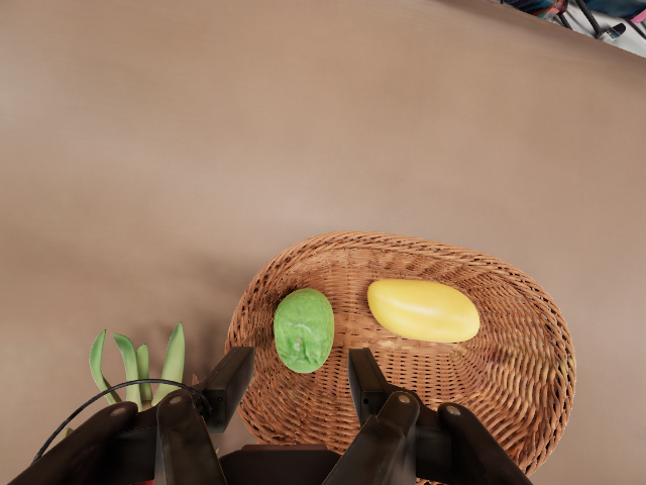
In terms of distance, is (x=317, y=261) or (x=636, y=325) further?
(x=636, y=325)

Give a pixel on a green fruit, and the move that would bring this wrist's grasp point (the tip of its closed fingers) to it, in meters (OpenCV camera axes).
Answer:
(298,331), offset (-0.006, -0.007, 0.024)

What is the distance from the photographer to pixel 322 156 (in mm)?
280

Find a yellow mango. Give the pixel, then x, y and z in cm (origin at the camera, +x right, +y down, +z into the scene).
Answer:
(448, 311), at (12.5, 6.9, 20.1)

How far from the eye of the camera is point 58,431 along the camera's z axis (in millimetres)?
65

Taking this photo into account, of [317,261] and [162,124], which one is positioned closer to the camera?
[317,261]

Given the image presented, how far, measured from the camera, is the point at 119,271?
0.872 ft

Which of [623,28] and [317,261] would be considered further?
[623,28]

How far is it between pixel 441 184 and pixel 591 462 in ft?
1.35

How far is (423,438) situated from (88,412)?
40.4 centimetres

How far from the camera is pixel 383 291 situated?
8.46 inches

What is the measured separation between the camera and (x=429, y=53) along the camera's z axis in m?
0.29

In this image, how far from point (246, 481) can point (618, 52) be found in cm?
62.1

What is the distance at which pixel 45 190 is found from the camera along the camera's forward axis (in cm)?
27.0

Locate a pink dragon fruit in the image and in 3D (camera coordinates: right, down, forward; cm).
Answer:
[134, 367], at (-17.4, 11.5, 18.7)

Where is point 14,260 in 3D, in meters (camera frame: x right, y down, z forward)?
(-0.403, 0.023, 0.264)

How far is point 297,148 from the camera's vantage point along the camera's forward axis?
280 mm

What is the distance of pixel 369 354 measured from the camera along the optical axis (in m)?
0.14

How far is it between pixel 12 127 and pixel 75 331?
0.947 feet

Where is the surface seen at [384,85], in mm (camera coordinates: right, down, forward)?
(87, -223, 287)
